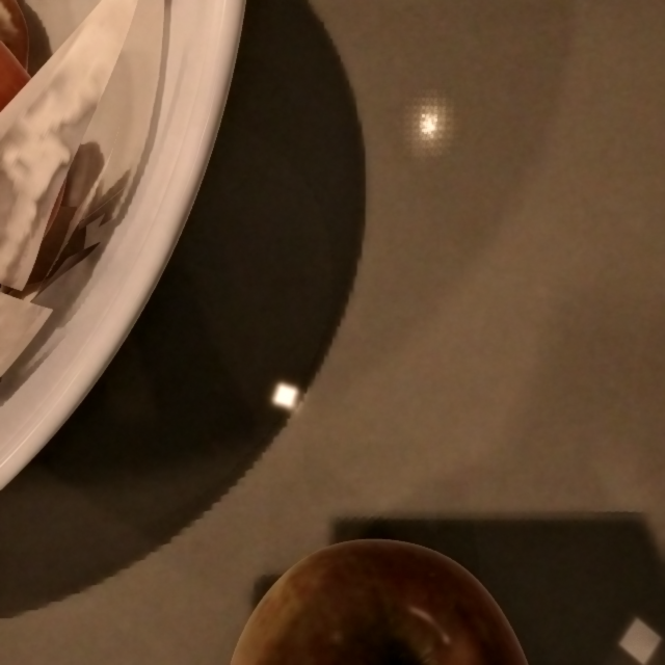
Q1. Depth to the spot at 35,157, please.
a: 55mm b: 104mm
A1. b

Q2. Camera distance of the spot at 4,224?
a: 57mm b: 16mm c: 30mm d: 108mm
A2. d

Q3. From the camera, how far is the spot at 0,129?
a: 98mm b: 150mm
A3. a

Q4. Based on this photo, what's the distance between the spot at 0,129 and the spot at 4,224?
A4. 18mm

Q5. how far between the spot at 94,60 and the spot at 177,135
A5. 19mm

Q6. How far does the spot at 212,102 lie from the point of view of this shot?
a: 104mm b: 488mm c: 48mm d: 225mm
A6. a

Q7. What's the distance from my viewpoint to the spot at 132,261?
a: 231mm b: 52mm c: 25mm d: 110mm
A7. d

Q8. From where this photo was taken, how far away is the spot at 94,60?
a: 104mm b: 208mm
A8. a

